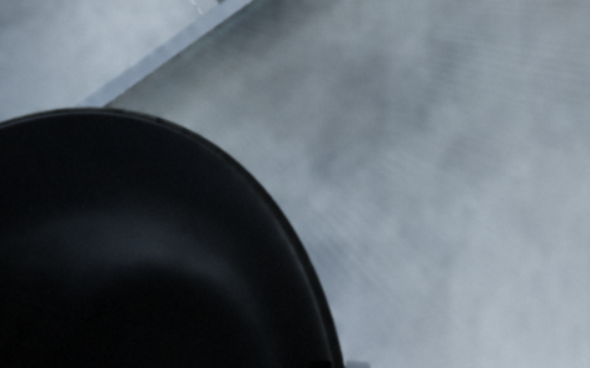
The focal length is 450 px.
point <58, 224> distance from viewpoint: 17.4 cm.
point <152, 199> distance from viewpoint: 16.6 cm.
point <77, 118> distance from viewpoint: 13.5 cm.
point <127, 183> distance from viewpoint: 16.3 cm.
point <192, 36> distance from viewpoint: 20.4 cm.
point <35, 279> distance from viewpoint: 18.0 cm.
